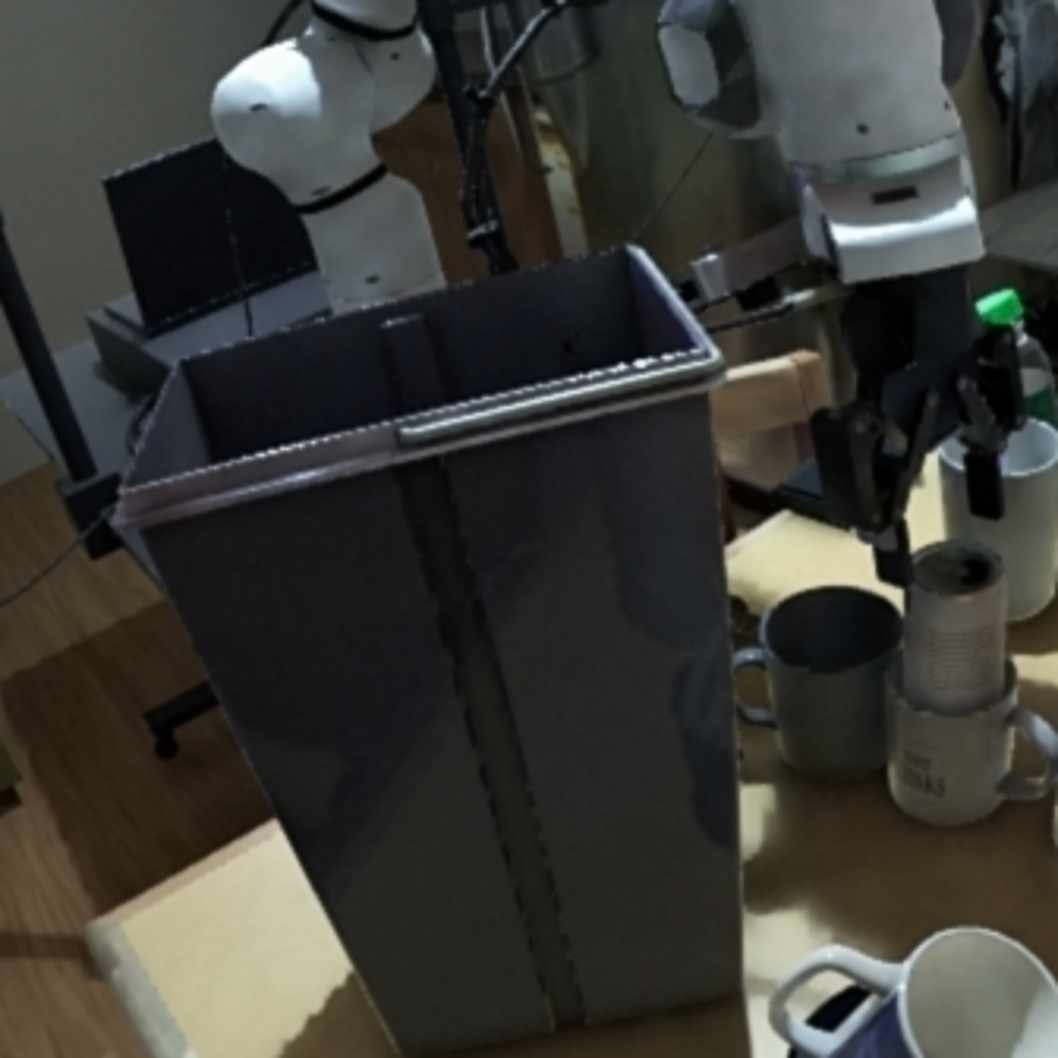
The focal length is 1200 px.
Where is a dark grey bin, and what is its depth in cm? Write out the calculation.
Position in the image: (436, 625)
Edges: (230, 722), (730, 607)
Apparent span = √((730 − 230)² + (722 − 607)²) = 513 px
Physical span ≈ 20.2 cm
Distance = focal length × physical span ÷ apparent span = 1200 × 20.2 ÷ 513 = 47.3 cm
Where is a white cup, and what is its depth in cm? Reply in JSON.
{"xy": [977, 763], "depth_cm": 60.0}
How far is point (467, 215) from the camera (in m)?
0.507
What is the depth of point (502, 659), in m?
0.459
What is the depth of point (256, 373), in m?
0.539
